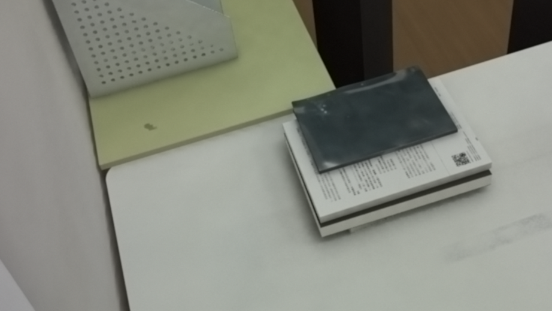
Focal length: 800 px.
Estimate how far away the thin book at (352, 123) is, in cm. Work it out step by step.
Actual span ≈ 21.1 cm
Endpoints: (305, 138), (438, 98)
Span in the image = √((438 − 305)² + (138 − 98)²) = 139 px
Depth = focal length × actual span / span in the image = 800 × 21.1 / 139 = 121.4 cm
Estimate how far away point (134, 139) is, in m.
1.262
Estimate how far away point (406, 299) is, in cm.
104.2
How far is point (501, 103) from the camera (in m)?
1.263
